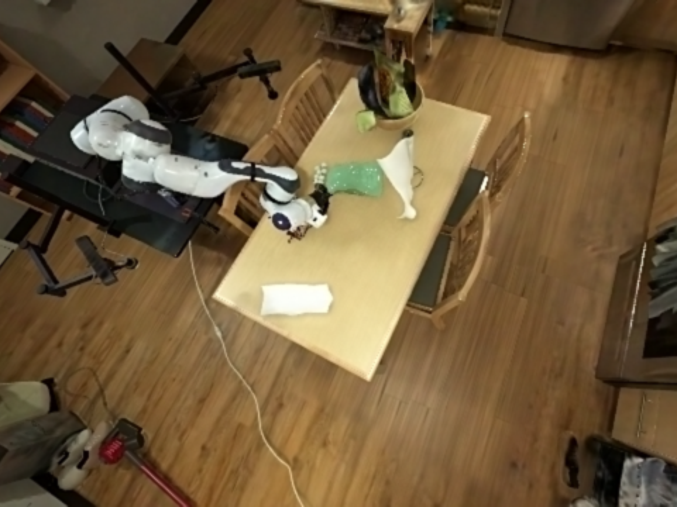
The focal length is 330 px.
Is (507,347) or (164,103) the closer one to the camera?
(164,103)

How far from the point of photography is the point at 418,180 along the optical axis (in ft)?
4.68

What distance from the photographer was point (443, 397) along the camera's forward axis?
1.78m

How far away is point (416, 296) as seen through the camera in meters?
1.58

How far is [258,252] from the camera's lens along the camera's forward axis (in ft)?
4.84

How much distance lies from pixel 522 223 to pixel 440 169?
38.22 inches

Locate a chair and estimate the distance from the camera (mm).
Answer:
[423, 295], 1573 mm

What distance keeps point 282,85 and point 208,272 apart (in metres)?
1.72

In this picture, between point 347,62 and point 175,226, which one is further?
point 347,62

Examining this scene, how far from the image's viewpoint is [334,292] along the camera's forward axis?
1.33m

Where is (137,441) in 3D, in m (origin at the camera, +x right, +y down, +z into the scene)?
(-1.129, 1.076, 2.012)

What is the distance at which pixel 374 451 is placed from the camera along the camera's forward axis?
1.77m

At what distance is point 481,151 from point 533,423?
176.4 cm

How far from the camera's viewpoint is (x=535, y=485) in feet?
5.08

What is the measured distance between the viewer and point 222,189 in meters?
1.06

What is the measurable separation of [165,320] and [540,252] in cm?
249.8

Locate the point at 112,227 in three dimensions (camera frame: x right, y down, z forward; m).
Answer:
(-0.991, -0.118, 1.578)

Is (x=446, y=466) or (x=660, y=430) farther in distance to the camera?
(x=446, y=466)

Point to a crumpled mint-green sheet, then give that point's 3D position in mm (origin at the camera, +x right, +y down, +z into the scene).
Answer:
(337, 182), at (8, -300, 1371)
